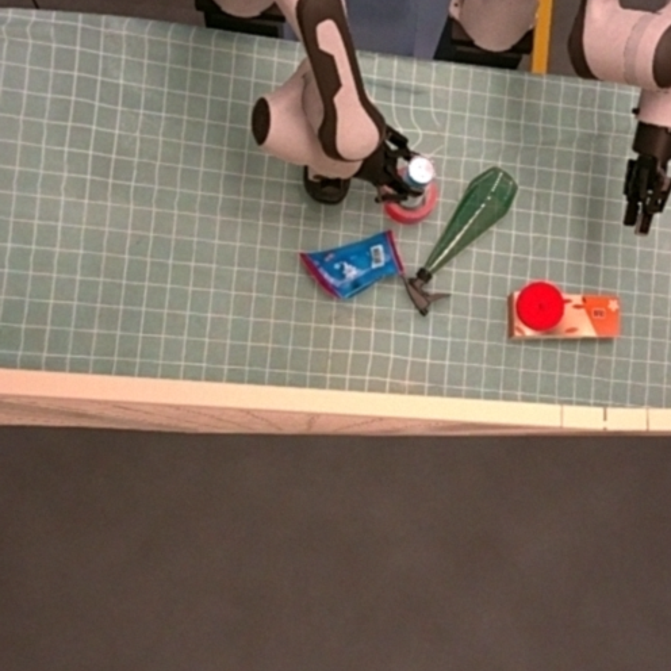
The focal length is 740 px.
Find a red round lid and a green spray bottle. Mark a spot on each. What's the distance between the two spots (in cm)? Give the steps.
Red round lid: at (539, 309), depth ≈ 144.3 cm
Green spray bottle: at (484, 199), depth ≈ 140.3 cm
Difference across the image ≈ 23.1 cm
Depth difference = 144.3 - 140.3 = 4.0 cm
Total distance = √(difference across the image² + depth difference²) = √(23.1² + 4.0²) = 23.4 cm
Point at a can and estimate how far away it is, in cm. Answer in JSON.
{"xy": [413, 176], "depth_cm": 131.3}
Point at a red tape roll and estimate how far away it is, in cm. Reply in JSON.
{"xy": [417, 217], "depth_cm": 142.5}
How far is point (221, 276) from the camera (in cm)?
139.7
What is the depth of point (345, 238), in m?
1.444
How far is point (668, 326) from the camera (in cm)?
155.8
